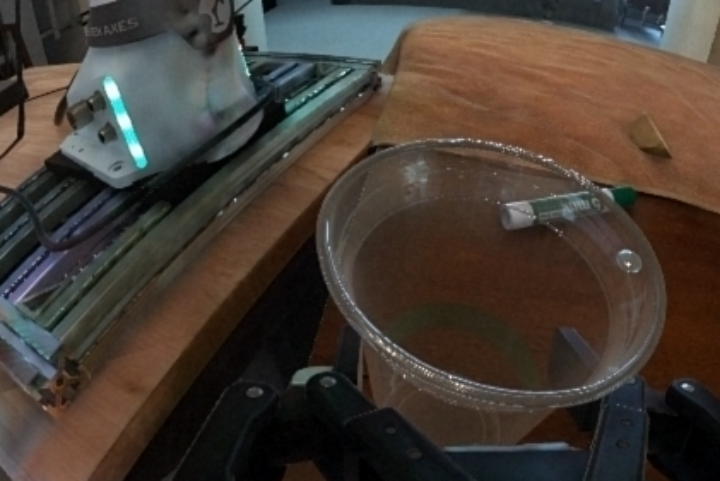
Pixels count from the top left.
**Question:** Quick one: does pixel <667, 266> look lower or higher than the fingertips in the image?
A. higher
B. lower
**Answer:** A

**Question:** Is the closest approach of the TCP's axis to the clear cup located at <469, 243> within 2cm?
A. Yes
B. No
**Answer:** B

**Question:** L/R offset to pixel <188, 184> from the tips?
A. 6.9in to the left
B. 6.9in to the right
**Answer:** A

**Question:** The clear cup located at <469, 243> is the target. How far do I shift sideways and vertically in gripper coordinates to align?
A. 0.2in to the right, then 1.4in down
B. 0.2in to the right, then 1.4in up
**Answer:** B

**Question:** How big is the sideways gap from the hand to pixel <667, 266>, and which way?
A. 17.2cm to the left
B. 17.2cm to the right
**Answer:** B

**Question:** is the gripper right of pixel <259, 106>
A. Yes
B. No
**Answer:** A

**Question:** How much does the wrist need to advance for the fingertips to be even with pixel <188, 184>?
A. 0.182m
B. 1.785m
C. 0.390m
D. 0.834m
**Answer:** A

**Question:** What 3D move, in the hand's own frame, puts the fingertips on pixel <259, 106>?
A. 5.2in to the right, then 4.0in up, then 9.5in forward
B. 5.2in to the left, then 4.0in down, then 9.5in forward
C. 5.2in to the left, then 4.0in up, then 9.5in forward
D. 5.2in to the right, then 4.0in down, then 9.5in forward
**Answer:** C

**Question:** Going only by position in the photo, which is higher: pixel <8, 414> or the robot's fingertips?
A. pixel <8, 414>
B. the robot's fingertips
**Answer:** B

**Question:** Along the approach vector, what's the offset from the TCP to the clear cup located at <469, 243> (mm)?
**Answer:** 9mm.

